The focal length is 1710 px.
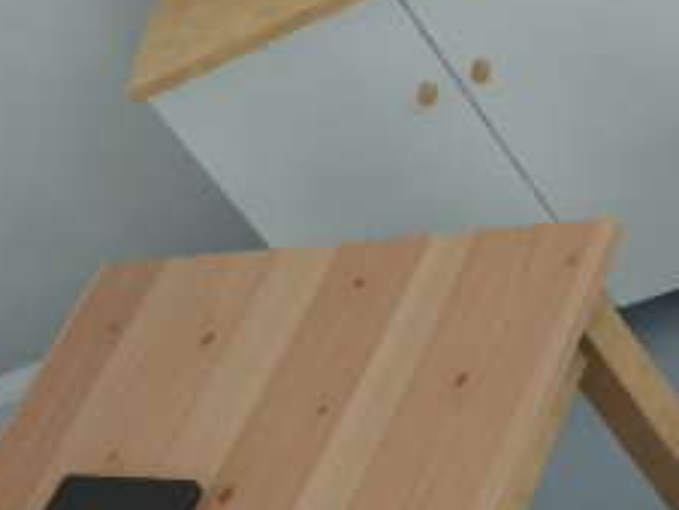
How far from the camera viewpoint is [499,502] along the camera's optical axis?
149.0cm

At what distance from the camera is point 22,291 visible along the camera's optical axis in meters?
3.312

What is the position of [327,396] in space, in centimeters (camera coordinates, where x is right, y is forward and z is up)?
(-1.3, 171.7, -14.2)

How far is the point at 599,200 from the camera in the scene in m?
2.408

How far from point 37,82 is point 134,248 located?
1.335 feet

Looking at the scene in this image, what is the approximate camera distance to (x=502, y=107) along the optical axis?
91.10 inches

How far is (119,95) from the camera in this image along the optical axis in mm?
2943

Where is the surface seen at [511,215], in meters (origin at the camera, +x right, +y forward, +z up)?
(0.241, 2.445, 0.055)

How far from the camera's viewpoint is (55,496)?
1.832 m

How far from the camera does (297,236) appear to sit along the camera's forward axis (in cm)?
252.1

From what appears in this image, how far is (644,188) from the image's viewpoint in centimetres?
238.4

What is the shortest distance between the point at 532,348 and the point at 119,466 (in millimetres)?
497

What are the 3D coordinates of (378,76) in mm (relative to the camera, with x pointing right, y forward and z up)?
(51, 2302, 238)

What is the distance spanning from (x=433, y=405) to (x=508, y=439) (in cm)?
10.8

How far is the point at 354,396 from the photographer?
5.555ft

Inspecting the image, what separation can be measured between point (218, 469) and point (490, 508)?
0.353m
